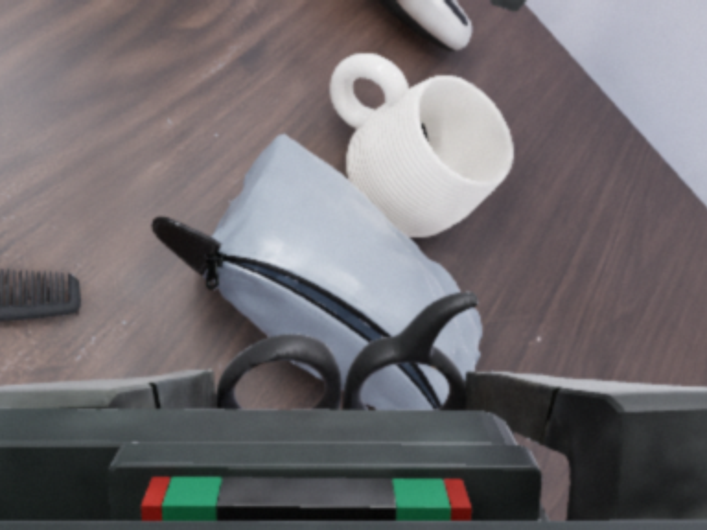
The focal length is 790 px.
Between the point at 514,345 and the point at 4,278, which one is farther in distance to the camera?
the point at 514,345

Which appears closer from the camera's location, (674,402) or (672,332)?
(674,402)

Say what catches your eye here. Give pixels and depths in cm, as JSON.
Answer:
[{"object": "white mug", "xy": [459, 155], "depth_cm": 55.1}, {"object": "black comb", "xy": [39, 310], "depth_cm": 38.2}]

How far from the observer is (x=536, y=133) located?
0.66 meters

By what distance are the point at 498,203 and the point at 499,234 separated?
2.7cm

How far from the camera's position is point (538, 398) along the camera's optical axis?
0.13m

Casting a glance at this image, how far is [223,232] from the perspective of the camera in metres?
0.39

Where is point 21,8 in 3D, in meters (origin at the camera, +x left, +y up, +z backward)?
(0.189, 0.146, -0.441)

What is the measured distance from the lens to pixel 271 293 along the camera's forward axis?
376mm

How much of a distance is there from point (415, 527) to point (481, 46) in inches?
24.69

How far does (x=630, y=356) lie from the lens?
2.031 feet

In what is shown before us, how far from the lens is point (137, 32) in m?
0.48

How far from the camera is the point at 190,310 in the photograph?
1.415 feet

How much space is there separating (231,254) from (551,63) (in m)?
0.44

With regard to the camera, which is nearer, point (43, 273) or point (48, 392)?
point (48, 392)

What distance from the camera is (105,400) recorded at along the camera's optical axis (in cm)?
9.6

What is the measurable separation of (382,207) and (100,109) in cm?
17.9

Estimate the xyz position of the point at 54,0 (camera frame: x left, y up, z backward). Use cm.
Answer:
(17.5, 15.5, -45.5)
